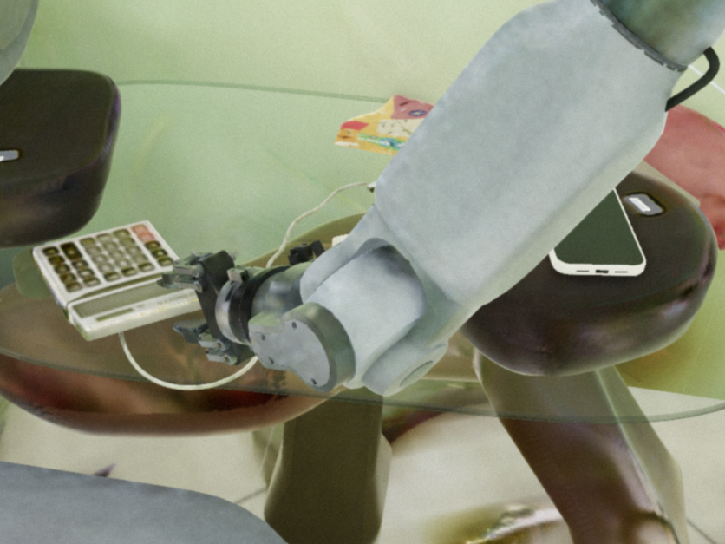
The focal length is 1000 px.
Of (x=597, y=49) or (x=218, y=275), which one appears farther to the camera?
(x=218, y=275)

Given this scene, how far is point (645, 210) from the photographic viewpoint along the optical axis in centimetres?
96.1

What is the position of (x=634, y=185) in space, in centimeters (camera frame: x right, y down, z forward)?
(27.0, -8.6, 99.7)

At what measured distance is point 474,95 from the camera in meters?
0.55

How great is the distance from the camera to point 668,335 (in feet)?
3.02

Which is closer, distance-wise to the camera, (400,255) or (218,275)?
(400,255)

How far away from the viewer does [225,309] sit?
0.77 meters

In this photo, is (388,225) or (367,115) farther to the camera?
(367,115)

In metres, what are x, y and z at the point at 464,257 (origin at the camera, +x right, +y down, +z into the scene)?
(0.058, -0.008, 0.569)

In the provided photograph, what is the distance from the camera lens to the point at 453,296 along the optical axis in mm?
590

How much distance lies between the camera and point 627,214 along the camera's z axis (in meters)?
0.95

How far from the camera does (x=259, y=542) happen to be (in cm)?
95.6

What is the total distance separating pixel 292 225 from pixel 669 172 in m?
0.44

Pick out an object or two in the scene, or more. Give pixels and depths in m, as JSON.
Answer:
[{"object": "white charging cable", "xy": [169, 384], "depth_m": 0.851}, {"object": "white desk calculator", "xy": [97, 296], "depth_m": 0.911}]

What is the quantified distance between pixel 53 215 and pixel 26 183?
4.3 cm

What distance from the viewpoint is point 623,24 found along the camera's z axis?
50.0 cm

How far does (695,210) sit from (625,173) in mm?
445

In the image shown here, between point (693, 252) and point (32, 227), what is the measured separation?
63.2 cm
